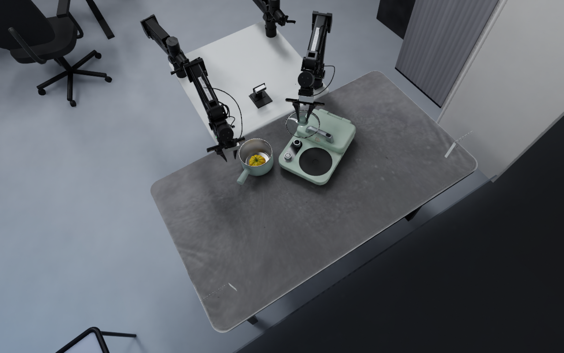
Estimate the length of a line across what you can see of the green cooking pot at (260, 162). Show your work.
True span ≈ 16.0 cm
Edge pixels: (240, 161), (273, 163)
Span in the image = √((273 - 240)² + (163 - 161)²) = 33 px
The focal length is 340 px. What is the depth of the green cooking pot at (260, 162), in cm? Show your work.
Distance from the camera = focal length × true span / span in the image = 340 × 16.0 / 33 = 164.8 cm
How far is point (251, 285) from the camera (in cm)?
137.5
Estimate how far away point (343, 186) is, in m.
1.570
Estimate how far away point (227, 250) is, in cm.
145.1
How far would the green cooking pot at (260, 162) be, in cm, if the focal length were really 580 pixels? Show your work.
Distance from the camera = focal length × true span / span in the image = 580 × 16.0 / 33 = 281.2 cm
